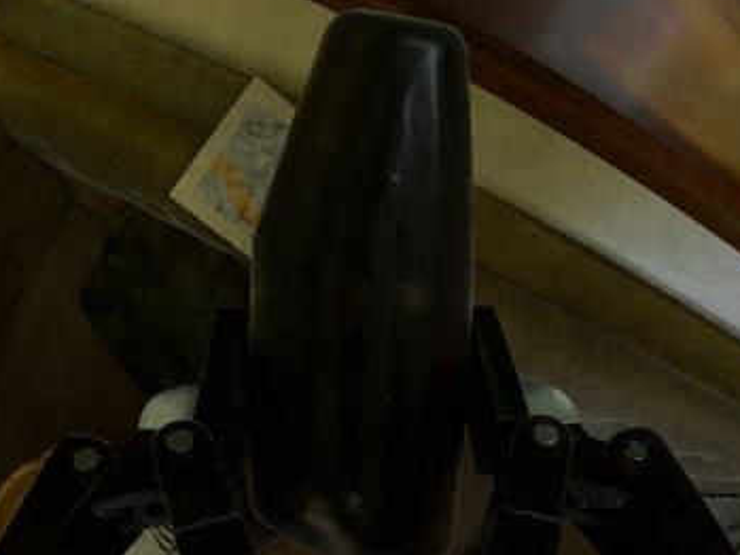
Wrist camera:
1. which of the surface at (605, 81) and the dark elongated block at (397, 397) does the camera see from farther away
the surface at (605, 81)
2. Estimate, in the real 3D scene, the distance from the dark elongated block at (397, 397) to the surface at (331, 278).
2.9 centimetres
3. From the camera's point of view, which is nearer: the surface at (174, 278) or the surface at (331, 278)?
the surface at (331, 278)
4. Let me know whether the surface at (34, 318) is farther from the camera than 30 centimetres.
yep
5. Say the depth of the surface at (83, 316).
76.1 centimetres
6. Say the depth of the surface at (677, 403).
61.6 centimetres
